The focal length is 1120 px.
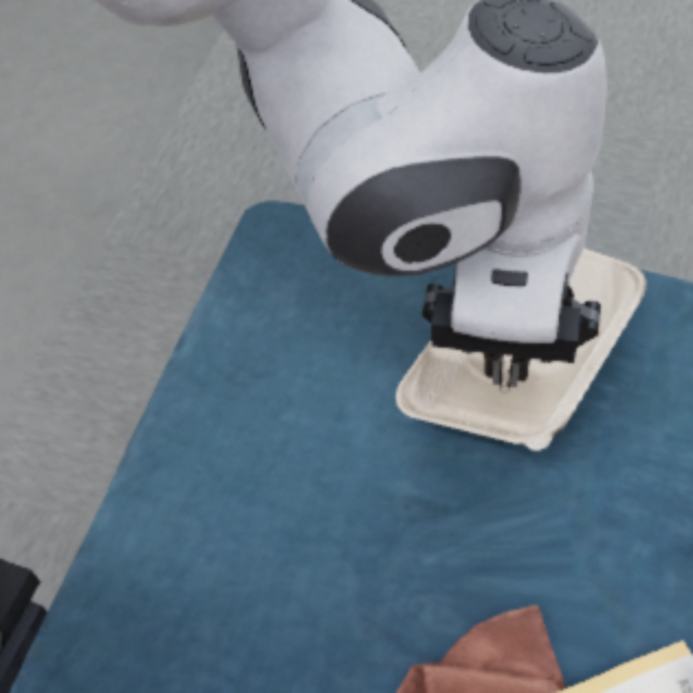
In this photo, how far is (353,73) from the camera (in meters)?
0.61

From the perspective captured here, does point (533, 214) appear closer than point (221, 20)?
No

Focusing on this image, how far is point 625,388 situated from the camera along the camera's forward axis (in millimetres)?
880

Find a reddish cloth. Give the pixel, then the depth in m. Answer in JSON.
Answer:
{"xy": [478, 685], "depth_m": 0.753}

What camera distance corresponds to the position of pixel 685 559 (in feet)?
2.63

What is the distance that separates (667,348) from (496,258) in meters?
0.28

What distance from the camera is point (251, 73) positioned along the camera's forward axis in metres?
0.65

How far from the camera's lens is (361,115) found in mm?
592

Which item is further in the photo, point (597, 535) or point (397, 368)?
point (397, 368)

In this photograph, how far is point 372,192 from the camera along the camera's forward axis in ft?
1.89

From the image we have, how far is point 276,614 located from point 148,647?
0.09 meters

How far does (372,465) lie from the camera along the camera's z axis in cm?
86.1

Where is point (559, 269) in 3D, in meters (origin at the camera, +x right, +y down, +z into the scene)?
(0.128, -0.046, 0.666)

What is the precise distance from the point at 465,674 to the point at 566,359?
22.8 cm

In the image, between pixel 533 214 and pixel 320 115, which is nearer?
pixel 320 115

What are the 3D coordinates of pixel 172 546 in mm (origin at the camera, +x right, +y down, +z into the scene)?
(-127, 147, 839)

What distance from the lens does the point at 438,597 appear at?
2.627 ft

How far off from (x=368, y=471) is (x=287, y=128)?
322 millimetres
